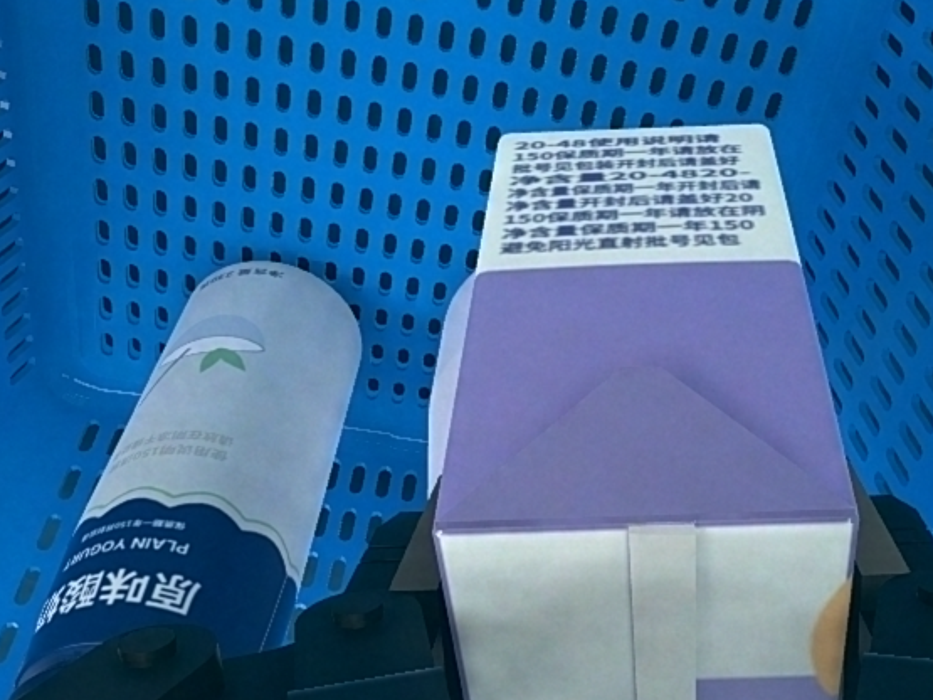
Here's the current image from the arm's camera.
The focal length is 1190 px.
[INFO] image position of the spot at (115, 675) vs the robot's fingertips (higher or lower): Lower.
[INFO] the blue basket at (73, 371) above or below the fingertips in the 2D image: Above.
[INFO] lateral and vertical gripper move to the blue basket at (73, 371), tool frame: Left: 0.162 metres, down: 0.030 metres.
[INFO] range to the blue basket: 0.344 metres.
